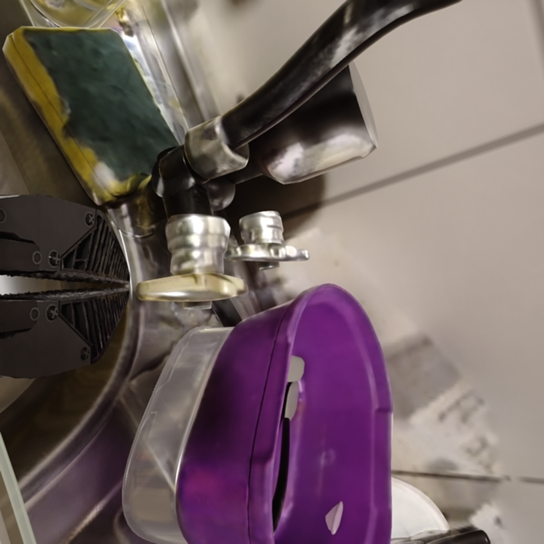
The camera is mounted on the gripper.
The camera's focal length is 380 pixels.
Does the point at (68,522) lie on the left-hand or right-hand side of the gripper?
Left.
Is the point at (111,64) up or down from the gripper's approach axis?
Up.
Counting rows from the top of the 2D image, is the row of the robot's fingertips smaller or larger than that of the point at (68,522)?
Smaller.
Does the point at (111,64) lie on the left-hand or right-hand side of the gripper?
Left.
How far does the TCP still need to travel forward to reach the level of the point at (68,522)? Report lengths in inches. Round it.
Around 1 in.
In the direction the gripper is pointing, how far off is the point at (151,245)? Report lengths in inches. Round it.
Around 4 in.
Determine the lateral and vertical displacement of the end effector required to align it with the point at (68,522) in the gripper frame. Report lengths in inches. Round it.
Left by 2 in; down by 5 in.
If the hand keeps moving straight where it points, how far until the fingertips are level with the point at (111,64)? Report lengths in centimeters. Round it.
Around 7 cm.
